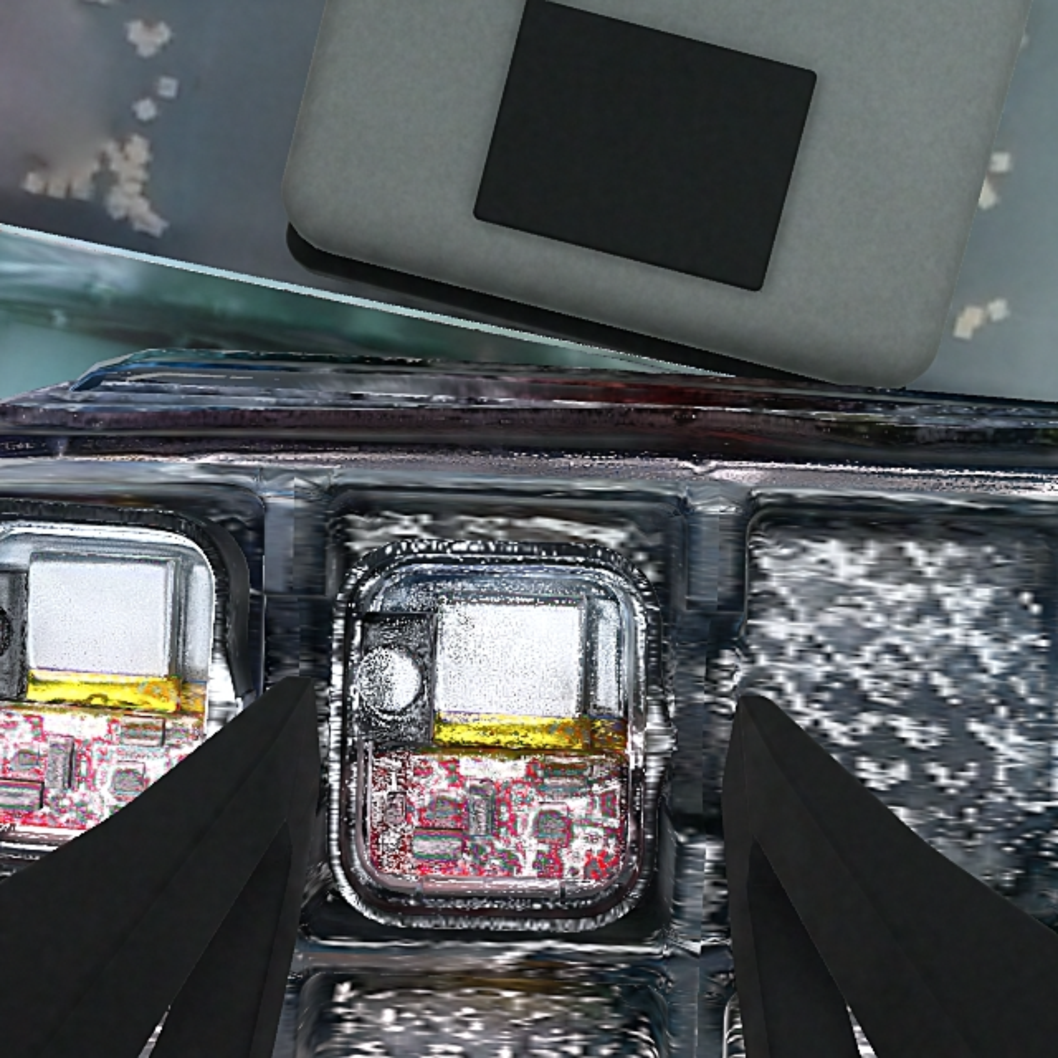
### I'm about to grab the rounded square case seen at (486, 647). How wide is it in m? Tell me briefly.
Looks like 0.039 meters.

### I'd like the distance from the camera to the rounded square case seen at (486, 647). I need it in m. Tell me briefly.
Around 0.134 meters.

